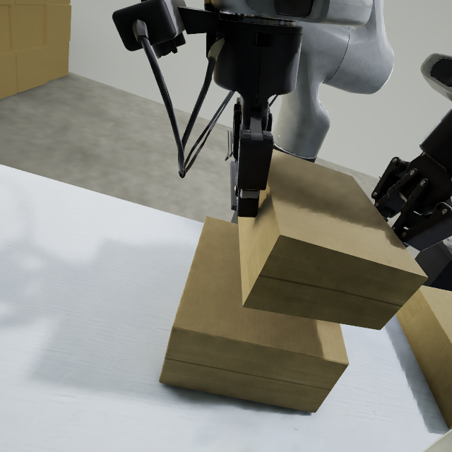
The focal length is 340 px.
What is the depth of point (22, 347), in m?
0.37
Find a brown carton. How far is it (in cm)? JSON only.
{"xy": [359, 277], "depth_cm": 30.4}
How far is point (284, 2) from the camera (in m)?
0.23
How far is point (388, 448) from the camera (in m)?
0.42
